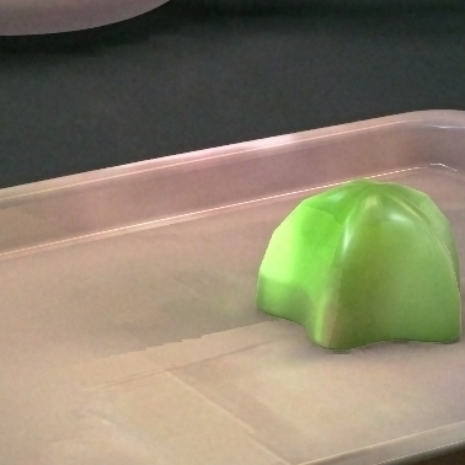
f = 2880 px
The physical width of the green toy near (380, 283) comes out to 3.9 cm.
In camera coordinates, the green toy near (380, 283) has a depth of 54.2 cm.
